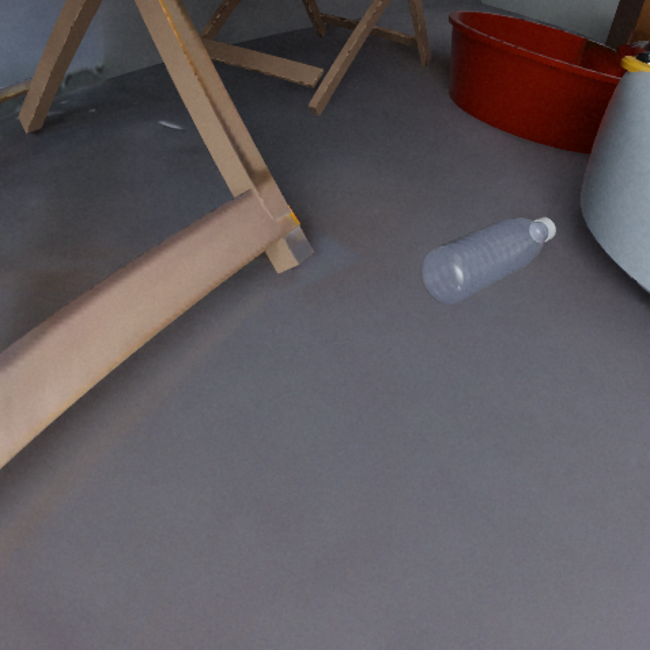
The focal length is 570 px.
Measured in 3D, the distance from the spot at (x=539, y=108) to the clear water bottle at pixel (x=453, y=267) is 61.3 cm.
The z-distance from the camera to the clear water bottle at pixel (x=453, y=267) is 55.1 cm.
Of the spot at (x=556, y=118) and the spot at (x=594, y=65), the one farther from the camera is the spot at (x=594, y=65).
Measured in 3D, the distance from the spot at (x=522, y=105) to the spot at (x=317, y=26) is 72.5 cm.
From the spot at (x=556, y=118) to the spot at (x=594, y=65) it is 44.5 cm.
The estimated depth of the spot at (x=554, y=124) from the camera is 98.1 cm.
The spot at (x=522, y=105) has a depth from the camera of 98.3 cm.
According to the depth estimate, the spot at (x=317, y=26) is 142.5 cm from the camera.
